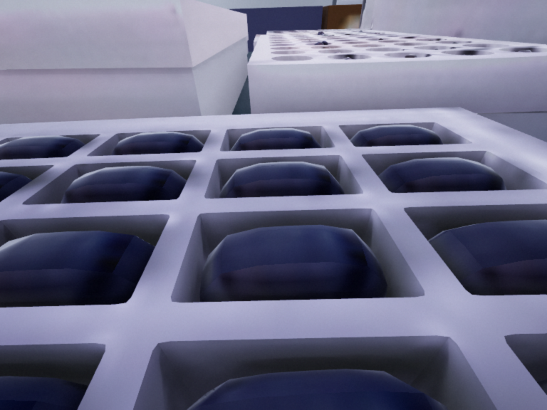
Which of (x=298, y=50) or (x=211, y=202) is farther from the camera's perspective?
(x=298, y=50)

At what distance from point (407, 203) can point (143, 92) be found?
0.193 metres

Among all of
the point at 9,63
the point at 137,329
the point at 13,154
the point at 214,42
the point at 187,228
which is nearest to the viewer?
the point at 137,329

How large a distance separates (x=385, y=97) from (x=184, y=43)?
0.145 metres

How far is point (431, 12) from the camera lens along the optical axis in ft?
1.292

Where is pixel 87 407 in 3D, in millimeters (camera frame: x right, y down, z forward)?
(-25, 27, 34)

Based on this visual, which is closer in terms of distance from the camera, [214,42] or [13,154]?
[13,154]

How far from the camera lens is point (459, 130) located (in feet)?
0.365

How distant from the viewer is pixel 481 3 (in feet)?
0.992

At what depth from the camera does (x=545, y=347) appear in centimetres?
4.3

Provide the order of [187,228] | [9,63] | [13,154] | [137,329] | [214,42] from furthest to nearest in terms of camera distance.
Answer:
[214,42]
[9,63]
[13,154]
[187,228]
[137,329]

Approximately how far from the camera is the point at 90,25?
156 millimetres

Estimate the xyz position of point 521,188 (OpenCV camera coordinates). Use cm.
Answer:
(8.2, -0.5, 8.2)

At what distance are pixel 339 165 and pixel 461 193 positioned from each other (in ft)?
0.131

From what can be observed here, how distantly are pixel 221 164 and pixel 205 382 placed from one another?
0.229ft

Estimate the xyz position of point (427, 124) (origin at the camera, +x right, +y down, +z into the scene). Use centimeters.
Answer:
(7.6, -3.9, 12.2)

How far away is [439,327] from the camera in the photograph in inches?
1.61

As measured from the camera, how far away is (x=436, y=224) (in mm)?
71

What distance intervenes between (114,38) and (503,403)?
0.226 meters

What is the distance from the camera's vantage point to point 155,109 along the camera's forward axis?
190 mm

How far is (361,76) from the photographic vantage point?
178 millimetres

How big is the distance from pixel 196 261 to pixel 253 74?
0.158 metres
